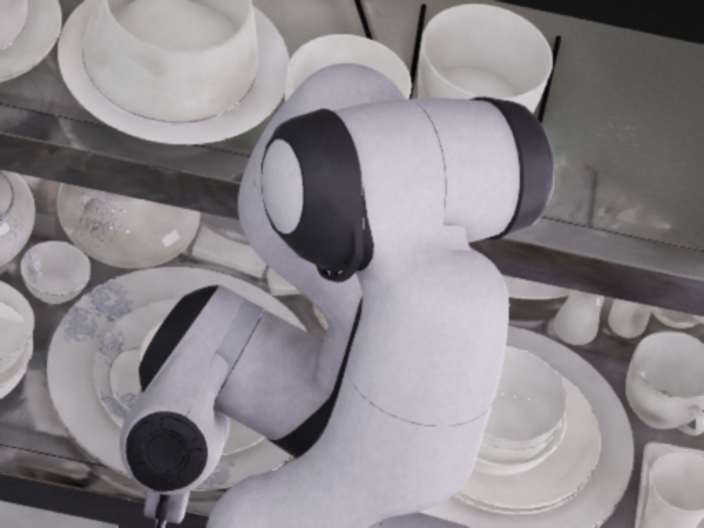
- the white cup at pixel (664, 356) depth value (m): 2.53
- distance camera to the spot at pixel (481, 378) (m): 1.77
- the spot at pixel (585, 341) observed depth (m): 2.57
- farther from lens, the spot at pixel (305, 238) or the spot at pixel (191, 139): spot at pixel (191, 139)
- the spot at pixel (433, 121) z-depth (m): 1.77
- the spot at pixel (227, 387) camera range (m): 2.11
